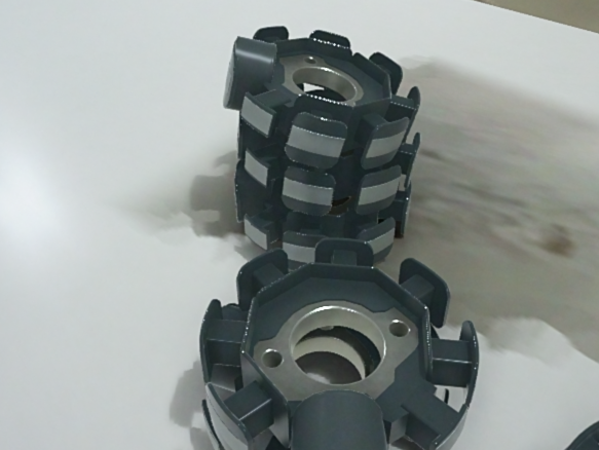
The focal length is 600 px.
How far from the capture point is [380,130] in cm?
23.2

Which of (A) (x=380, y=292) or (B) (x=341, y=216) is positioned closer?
(A) (x=380, y=292)

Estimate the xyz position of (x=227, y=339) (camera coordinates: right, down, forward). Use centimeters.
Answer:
(-2.3, 3.5, 19.1)

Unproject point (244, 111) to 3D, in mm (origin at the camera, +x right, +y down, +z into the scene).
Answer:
(-22, -46, 237)

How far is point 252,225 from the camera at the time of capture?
0.27 m

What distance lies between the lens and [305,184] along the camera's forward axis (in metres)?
0.25

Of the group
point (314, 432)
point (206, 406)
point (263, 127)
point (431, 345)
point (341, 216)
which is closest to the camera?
point (314, 432)

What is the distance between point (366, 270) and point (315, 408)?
5.8cm

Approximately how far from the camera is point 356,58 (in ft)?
0.91

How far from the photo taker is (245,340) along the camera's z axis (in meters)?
0.18

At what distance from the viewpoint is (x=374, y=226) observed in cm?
25.9

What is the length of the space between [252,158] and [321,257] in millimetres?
60

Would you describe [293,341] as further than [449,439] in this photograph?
Yes

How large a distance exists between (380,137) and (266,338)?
93mm

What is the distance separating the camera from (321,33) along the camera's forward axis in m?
0.28

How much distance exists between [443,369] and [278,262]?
0.07m

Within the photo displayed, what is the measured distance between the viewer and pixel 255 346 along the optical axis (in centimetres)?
19.1
